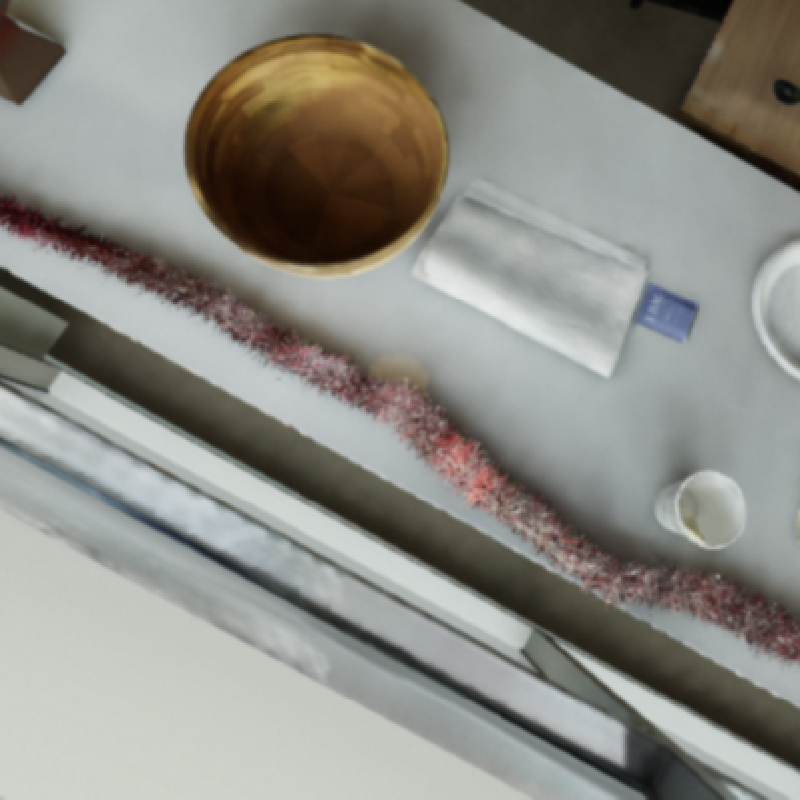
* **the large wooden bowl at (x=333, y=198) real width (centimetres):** 30.7
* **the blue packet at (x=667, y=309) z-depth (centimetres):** 101.4
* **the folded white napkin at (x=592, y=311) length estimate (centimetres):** 29.1
